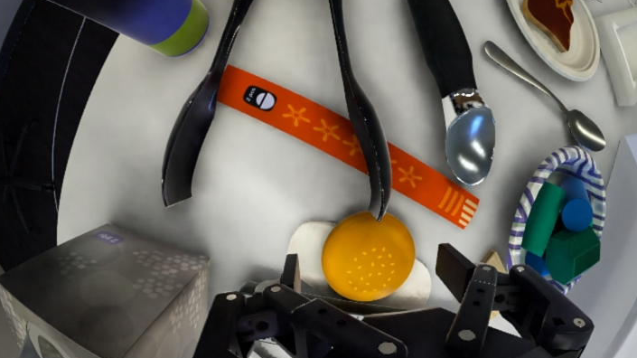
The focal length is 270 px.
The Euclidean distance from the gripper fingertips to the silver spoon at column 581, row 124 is 10.5 in.
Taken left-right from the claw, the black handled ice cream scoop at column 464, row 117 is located 2.8 in right.
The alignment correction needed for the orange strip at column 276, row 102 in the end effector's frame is 2.3 in left and 3.8 in up.
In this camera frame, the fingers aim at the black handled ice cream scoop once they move up.
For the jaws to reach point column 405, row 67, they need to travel 1.3 in right, 5.0 in up and 1.5 in forward.
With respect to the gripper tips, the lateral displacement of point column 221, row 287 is 4.4 in left.
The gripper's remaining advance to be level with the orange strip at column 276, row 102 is 1.3 in.
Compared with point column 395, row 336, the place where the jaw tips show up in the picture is higher.
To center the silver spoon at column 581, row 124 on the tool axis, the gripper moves 9.5 in right and 4.3 in up.
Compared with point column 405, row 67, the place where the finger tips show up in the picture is lower.
